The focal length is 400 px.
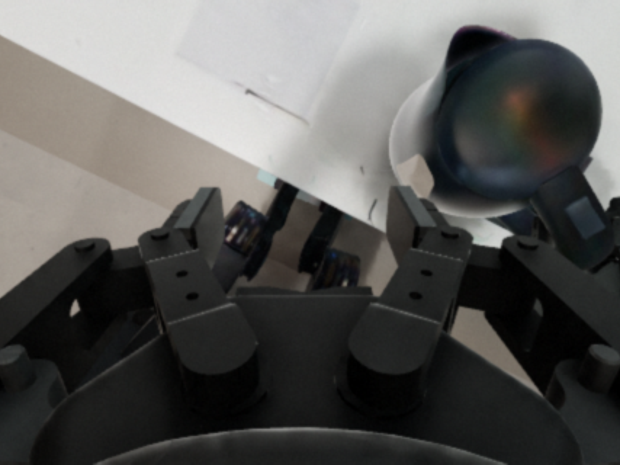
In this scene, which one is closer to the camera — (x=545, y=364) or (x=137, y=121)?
(x=545, y=364)

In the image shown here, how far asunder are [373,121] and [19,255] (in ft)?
4.47

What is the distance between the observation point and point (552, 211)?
0.993 ft

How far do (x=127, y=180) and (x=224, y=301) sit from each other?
1.34 meters

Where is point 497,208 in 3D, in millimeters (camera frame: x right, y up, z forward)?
(156, 20, 336)

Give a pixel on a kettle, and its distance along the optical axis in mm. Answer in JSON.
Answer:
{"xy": [494, 151], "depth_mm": 291}

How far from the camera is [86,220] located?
1.30 m

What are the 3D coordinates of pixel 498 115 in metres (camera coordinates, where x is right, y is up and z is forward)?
(0.133, 0.083, 0.286)

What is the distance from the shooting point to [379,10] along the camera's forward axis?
48.2 cm

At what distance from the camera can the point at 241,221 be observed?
0.75m

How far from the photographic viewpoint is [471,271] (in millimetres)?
108

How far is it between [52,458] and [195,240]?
0.07m

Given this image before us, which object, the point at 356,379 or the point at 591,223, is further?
the point at 591,223

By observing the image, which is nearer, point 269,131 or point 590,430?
point 590,430

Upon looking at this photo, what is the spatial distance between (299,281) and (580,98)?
44.65 inches

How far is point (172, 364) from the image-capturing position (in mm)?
70

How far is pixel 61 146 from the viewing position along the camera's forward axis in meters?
1.25

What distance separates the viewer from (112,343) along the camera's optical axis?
79.9 cm
